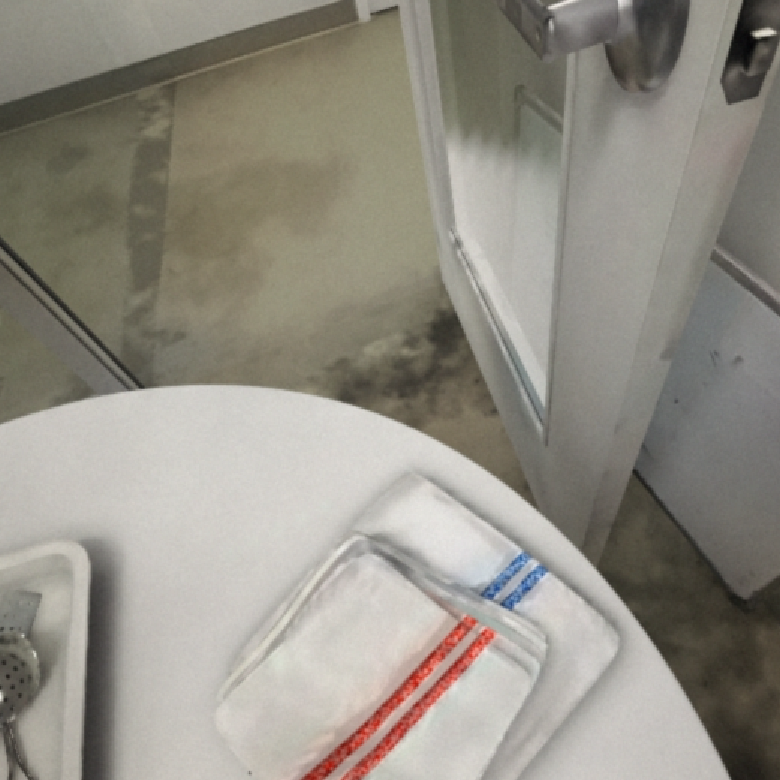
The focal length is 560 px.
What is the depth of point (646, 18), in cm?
30.8
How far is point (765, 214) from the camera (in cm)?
69.1
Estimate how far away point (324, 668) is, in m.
0.344
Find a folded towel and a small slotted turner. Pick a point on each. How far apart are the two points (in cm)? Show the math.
Folded towel: at (407, 657), depth ~ 35.1 cm
Small slotted turner: at (18, 620), depth ~ 41.9 cm
Offset in the image plane ~ 30.0 cm
Depth offset = 41.9 - 35.1 = 6.8 cm
Total distance = sqrt(offset in the image plane**2 + depth offset**2) = sqrt(30.0**2 + 6.8**2) = 30.8 cm
